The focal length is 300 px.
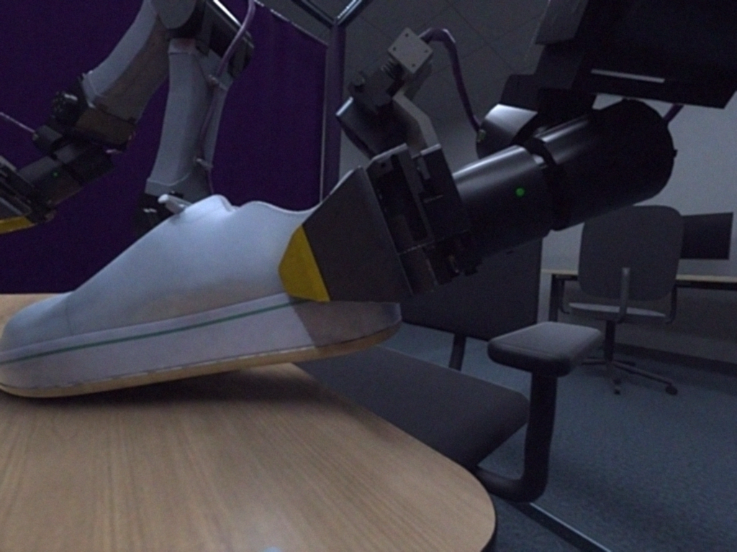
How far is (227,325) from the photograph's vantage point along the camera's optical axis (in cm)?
16.2

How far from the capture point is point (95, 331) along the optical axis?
16.1cm

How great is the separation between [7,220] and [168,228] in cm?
44.4

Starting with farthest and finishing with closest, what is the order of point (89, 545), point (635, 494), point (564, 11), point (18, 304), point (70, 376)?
point (635, 494)
point (18, 304)
point (70, 376)
point (564, 11)
point (89, 545)

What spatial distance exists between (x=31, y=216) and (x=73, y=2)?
50.29 inches

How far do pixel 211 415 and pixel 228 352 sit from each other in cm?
3.5

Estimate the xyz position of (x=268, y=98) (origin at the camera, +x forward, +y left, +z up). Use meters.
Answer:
(1.614, 0.540, 0.962)

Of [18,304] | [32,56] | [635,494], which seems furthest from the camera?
[32,56]

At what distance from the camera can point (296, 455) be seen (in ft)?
0.434

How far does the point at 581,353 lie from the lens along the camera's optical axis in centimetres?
31.6

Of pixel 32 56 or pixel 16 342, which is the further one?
pixel 32 56

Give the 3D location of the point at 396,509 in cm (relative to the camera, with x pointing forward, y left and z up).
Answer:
(10.5, -1.0, -8.3)

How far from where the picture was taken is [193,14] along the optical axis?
345mm

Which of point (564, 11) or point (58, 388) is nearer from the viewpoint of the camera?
point (564, 11)

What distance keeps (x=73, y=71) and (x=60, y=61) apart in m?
0.044

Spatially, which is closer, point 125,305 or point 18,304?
point 125,305

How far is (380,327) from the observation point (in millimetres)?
169

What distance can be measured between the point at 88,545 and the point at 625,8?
260 millimetres

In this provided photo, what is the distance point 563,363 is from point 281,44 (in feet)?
6.730

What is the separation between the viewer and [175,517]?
9.8 cm

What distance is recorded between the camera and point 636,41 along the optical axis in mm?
121

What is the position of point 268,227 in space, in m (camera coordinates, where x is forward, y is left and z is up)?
(0.167, 0.056, 0.027)

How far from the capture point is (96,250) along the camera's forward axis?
1.223 metres
